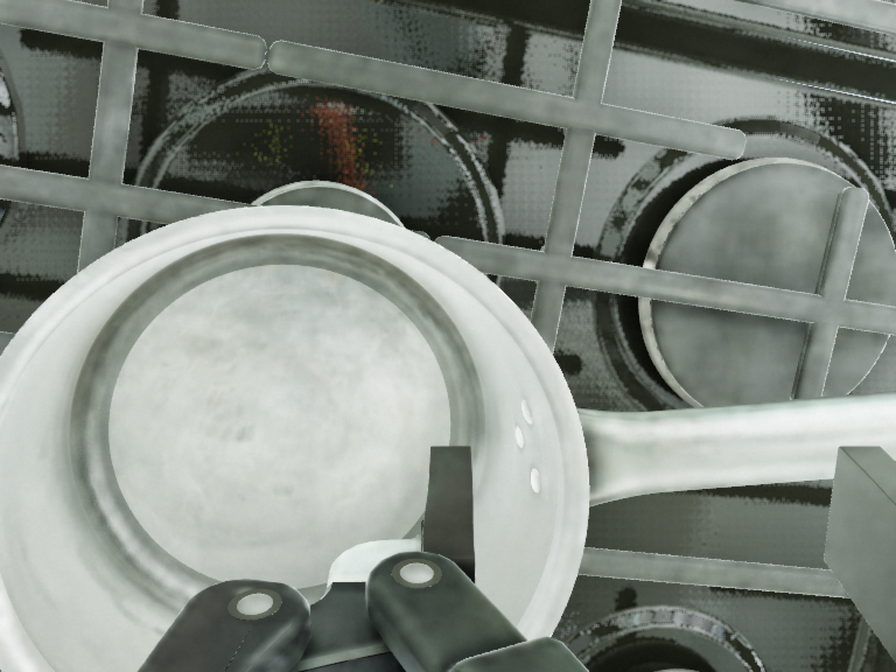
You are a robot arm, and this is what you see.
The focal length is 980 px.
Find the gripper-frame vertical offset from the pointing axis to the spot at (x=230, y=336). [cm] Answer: Down by 1.8 cm.
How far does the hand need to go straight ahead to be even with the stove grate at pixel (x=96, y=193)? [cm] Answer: 14.7 cm.
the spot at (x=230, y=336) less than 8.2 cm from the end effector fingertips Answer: No.
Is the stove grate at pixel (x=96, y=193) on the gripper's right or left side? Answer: Left.
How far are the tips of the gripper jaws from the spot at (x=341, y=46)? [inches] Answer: 9.8 in.
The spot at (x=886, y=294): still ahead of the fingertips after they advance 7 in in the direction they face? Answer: Yes.
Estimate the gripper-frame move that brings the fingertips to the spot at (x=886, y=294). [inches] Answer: Right by 5.5 in, then down by 1.1 in, then forward by 8.9 in.
